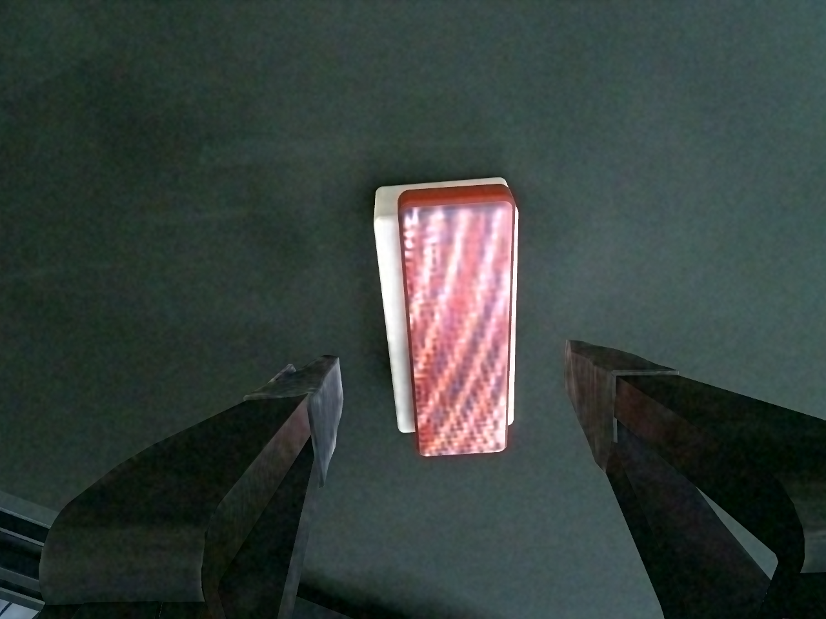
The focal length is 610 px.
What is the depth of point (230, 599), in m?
0.101
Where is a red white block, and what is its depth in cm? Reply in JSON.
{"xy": [433, 317], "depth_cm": 14.4}
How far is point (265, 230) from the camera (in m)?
0.164
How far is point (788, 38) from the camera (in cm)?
14.0
